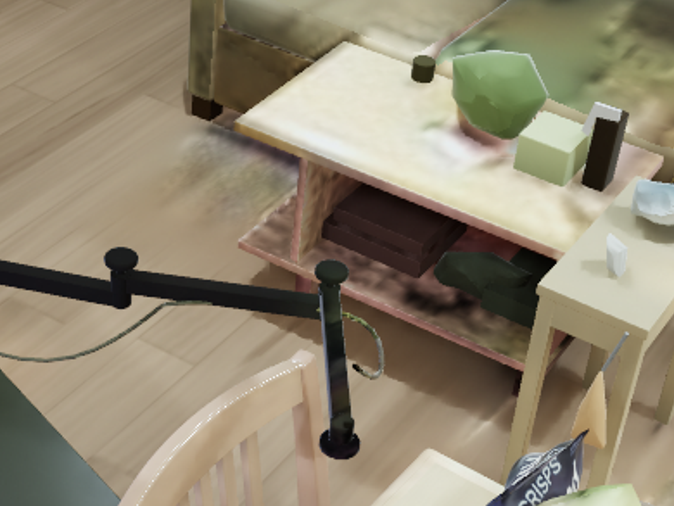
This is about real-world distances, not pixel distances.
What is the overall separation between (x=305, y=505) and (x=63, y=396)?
3.857 ft

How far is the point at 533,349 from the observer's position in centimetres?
271.1

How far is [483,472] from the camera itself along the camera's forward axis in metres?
2.982

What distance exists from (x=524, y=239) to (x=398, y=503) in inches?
45.19

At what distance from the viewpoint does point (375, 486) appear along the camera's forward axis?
292.1 cm

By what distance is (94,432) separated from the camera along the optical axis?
2.965 metres

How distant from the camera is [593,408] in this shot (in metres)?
2.612

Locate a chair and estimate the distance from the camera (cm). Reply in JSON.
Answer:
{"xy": [208, 448], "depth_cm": 176.4}

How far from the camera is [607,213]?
9.290ft

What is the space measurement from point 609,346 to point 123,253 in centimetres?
110.2

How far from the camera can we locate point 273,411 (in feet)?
6.084

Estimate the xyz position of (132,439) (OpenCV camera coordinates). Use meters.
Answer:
(-0.404, 0.368, 2.959)

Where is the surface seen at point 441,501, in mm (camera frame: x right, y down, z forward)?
(128, 305, 1843)

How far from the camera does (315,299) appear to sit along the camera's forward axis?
5.991 feet

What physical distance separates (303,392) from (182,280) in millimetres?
212
